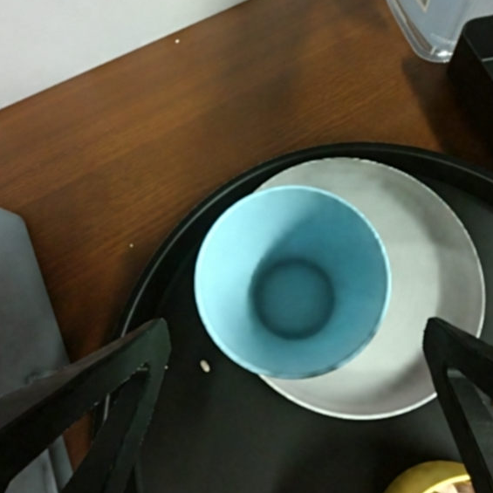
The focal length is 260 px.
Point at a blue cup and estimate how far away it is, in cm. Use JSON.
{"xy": [278, 311], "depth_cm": 17.4}
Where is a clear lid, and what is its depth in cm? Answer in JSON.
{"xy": [403, 22], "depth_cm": 31.2}
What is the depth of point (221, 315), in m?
0.110
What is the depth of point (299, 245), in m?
0.165
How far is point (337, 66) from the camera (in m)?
0.301
